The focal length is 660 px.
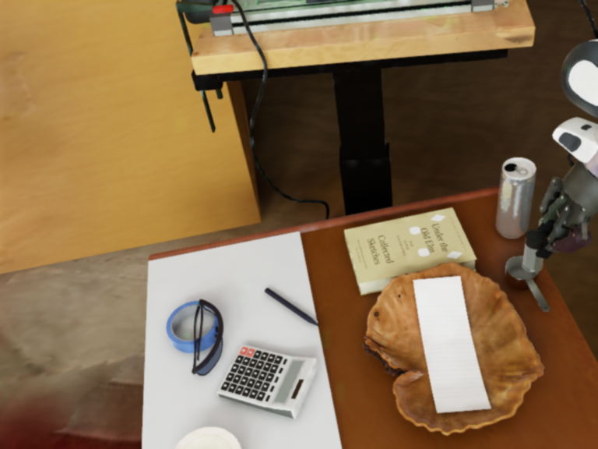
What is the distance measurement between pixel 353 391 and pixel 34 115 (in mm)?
1075

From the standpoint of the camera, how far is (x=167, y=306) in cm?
119.1

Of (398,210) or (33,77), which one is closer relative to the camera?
(398,210)

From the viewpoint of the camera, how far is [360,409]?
1.006m

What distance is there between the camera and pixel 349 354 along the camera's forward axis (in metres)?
1.078

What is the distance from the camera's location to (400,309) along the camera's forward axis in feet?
3.591

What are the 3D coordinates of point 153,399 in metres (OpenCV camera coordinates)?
(-0.234, 0.280, 1.059)

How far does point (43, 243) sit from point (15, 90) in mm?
514

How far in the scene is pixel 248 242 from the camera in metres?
1.277

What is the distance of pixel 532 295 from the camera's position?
110.9 centimetres

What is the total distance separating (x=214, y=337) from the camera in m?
1.113

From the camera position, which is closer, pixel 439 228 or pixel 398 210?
pixel 439 228

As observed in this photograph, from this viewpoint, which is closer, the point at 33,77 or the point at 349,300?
the point at 349,300

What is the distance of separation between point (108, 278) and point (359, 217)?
3.013 feet

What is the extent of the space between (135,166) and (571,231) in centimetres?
116.5

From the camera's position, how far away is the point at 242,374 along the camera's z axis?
1.051m

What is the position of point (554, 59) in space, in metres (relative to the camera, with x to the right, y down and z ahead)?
(0.904, -0.584, 2.347)
